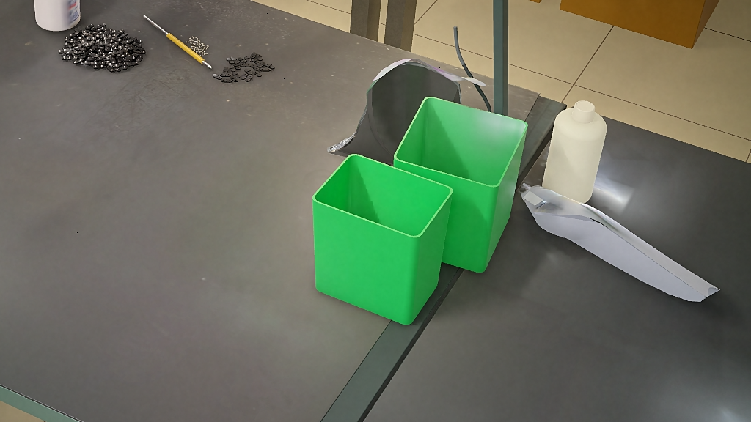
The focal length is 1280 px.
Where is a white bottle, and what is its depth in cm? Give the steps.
Pixel: (569, 152)
Opposite edges: (549, 148), (599, 160)
Apparent size = √((599 - 549)² + (160 - 148)²) = 51 px
Physical size ≈ 9.4 cm
Distance from the camera = focal length × physical size / apparent size = 1280 × 9.4 / 51 = 235.9 cm
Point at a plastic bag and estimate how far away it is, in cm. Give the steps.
Pixel: (571, 226)
Opposite edges: (520, 193), (712, 294)
Apparent size = √((712 - 520)² + (294 - 193)²) = 217 px
Physical size ≈ 39.4 cm
Distance from the camera = focal length × physical size / apparent size = 1280 × 39.4 / 217 = 232.4 cm
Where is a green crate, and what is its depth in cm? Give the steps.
Pixel: (389, 241)
Opposite edges: (352, 304), (400, 169)
Apparent size = √((400 - 352)² + (304 - 169)²) = 143 px
Physical size ≈ 23.9 cm
Distance from the camera = focal length × physical size / apparent size = 1280 × 23.9 / 143 = 213.9 cm
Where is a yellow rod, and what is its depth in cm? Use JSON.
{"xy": [193, 53], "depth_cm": 268.3}
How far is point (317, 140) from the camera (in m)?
2.50
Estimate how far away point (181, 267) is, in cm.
219.0
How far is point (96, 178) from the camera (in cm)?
235.8
